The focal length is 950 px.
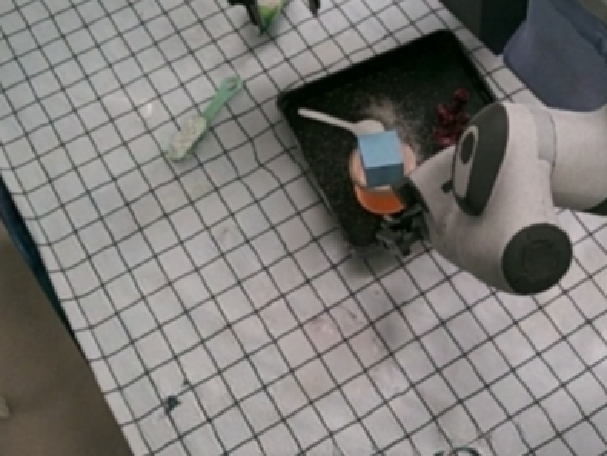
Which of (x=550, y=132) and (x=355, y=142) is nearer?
(x=550, y=132)

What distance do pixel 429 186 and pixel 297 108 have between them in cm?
43.5

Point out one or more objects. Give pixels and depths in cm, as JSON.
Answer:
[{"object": "white spoon", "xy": [371, 128], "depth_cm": 131.4}, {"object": "light blue block", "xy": [383, 166], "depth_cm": 115.9}, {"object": "green brush", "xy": [195, 134], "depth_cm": 134.7}]

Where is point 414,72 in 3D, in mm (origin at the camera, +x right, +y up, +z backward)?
(161, 226, -1362)

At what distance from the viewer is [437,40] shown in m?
1.364

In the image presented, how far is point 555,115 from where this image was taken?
879mm

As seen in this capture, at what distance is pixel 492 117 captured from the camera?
0.870 m

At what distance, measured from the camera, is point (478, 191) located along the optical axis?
2.856 ft

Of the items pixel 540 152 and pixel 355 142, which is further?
pixel 355 142

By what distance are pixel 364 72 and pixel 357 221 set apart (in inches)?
9.44

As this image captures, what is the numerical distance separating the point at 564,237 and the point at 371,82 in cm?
58.2

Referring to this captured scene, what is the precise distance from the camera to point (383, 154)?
1.166 metres

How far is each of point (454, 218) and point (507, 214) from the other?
10.4 cm

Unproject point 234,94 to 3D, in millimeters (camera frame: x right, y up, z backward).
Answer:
(-101, 196, -1389)

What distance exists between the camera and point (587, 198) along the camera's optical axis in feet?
2.914

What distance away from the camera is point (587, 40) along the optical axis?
1.409 m

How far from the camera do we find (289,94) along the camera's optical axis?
1335 mm
